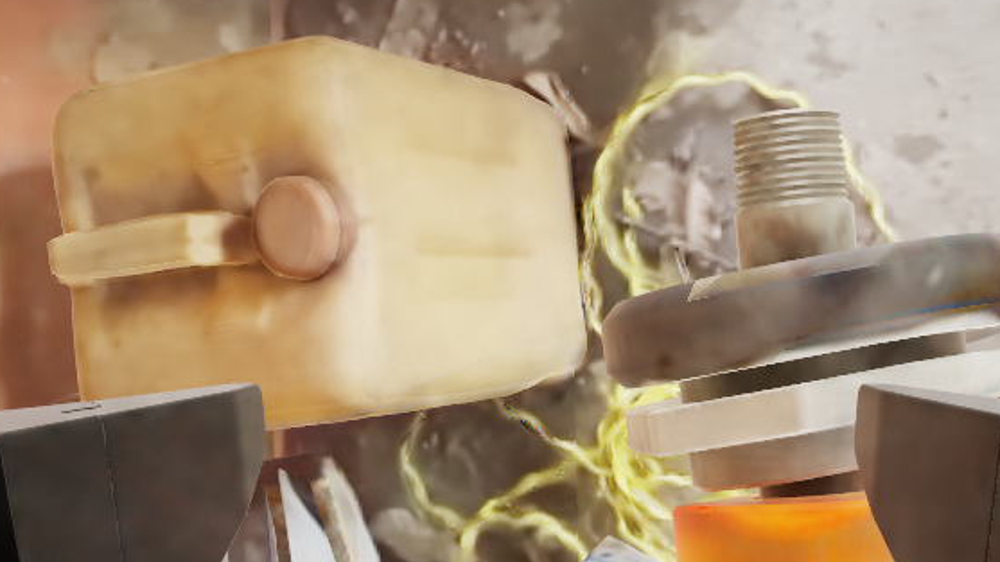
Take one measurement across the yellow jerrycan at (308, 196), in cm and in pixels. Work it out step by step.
Real span ≈ 23.1 cm
Opposite edges: (290, 39), (335, 421)
Apparent span = √((335 - 290)² + (421 - 39)²) = 385 px
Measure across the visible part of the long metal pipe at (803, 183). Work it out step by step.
Real span ≈ 1.9 cm
Opposite edges: (736, 193), (847, 177)
Apparent span = √((847 - 736)² + (193 - 177)²) = 112 px
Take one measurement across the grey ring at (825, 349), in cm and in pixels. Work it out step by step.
Real span ≈ 3.6 cm
Opposite edges: (807, 257), (850, 470)
Apparent span = √((850 - 807)² + (470 - 257)²) = 217 px
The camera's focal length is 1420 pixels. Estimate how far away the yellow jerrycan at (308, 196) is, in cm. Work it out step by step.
Distance = focal length × real span / apparent span = 1420 × 23.1 / 385 = 85.2 cm
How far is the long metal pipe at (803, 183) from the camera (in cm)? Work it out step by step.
Distance = focal length × real span / apparent span = 1420 × 1.9 / 112 = 24.1 cm
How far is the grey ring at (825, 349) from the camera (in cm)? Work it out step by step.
Distance = focal length × real span / apparent span = 1420 × 3.6 / 217 = 23.6 cm
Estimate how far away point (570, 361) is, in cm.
110.9
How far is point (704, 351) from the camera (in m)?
0.226
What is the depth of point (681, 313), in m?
0.229
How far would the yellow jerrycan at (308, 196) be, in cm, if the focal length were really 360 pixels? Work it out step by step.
Distance = focal length × real span / apparent span = 360 × 23.1 / 385 = 21.6 cm
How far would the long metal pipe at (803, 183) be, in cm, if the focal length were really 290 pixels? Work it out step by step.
Distance = focal length × real span / apparent span = 290 × 1.9 / 112 = 4.9 cm
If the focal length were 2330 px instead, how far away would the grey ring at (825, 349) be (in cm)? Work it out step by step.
Distance = focal length × real span / apparent span = 2330 × 3.6 / 217 = 38.7 cm
